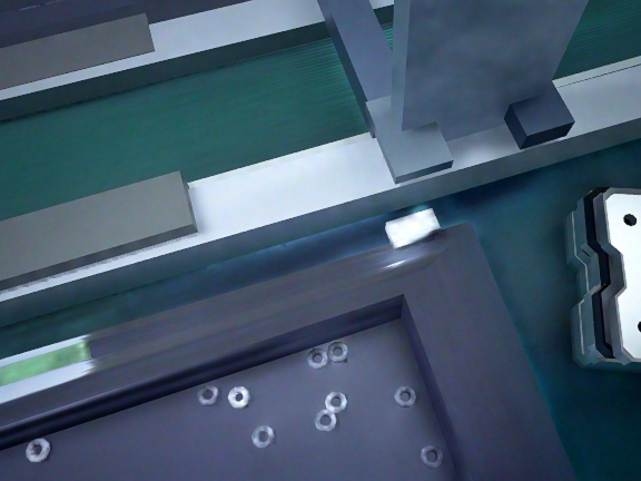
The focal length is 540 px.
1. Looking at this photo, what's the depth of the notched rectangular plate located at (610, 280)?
Looking through the camera, the notched rectangular plate located at (610, 280) is about 15.2 centimetres away.
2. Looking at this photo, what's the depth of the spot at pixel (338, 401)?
Looking through the camera, the spot at pixel (338, 401) is about 16.3 centimetres away.
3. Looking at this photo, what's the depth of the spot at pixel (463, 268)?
Looking through the camera, the spot at pixel (463, 268) is about 16.7 centimetres away.
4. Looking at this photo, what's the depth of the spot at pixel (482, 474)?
Looking through the camera, the spot at pixel (482, 474) is about 14.5 centimetres away.
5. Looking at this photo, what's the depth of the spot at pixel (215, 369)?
Looking through the camera, the spot at pixel (215, 369) is about 16.6 centimetres away.
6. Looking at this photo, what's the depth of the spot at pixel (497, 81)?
Looking through the camera, the spot at pixel (497, 81) is about 15.7 centimetres away.
